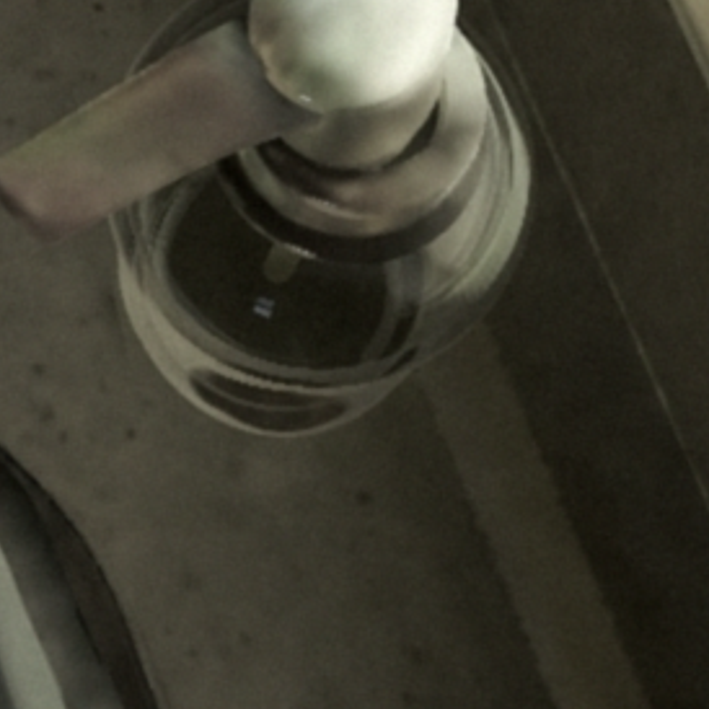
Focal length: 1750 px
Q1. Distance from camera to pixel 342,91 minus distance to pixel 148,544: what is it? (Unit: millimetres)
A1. -183

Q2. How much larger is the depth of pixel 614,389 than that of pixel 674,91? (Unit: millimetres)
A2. 76

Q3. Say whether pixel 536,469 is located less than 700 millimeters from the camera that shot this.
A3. Yes.

